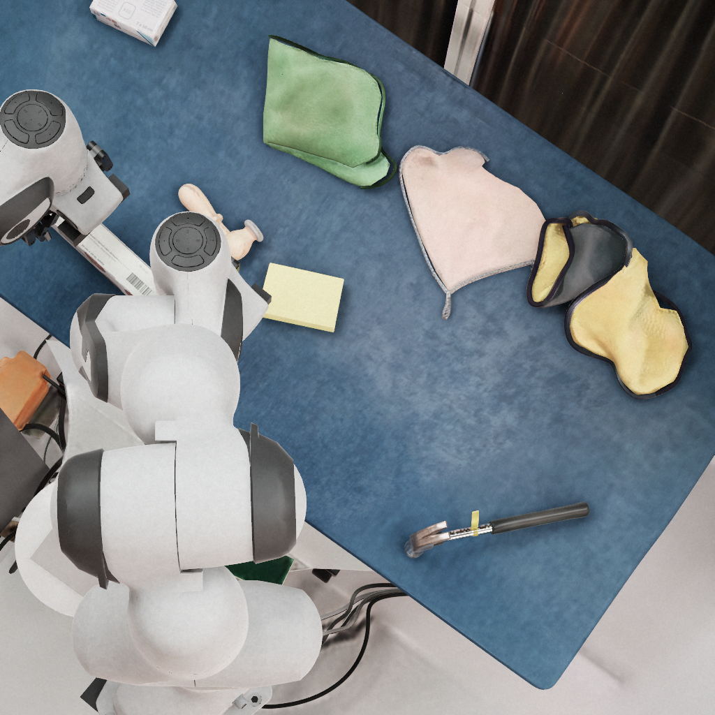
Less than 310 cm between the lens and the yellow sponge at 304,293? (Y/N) Y.
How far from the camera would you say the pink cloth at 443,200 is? Its depth is about 225 cm.
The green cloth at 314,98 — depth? Close to 227 cm.
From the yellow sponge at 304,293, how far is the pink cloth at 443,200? Approximately 22 cm.
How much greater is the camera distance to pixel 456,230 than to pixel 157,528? About 80 cm further away.
